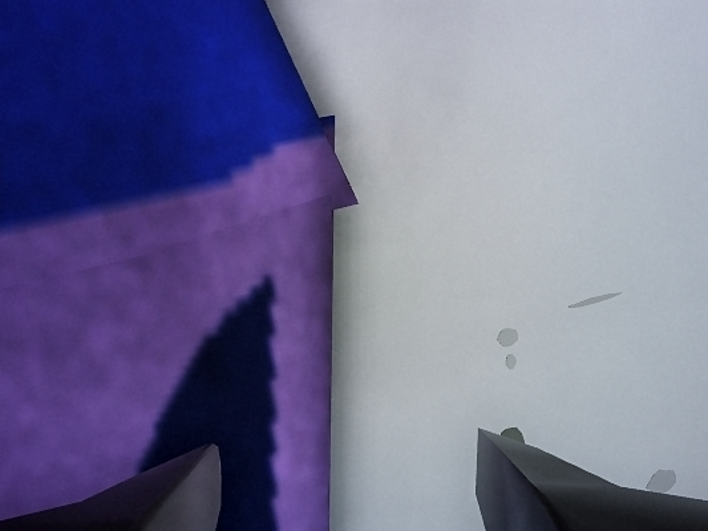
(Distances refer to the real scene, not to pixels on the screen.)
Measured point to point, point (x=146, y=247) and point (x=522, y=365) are 0.068m apart.
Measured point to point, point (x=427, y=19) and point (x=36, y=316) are 0.076m apart.
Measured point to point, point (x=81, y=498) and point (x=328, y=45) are 0.073m apart.
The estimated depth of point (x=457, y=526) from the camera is 0.133m.
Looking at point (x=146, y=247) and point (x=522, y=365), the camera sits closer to point (x=146, y=247).
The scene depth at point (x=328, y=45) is 0.127m.
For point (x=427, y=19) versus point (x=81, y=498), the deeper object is point (x=427, y=19).
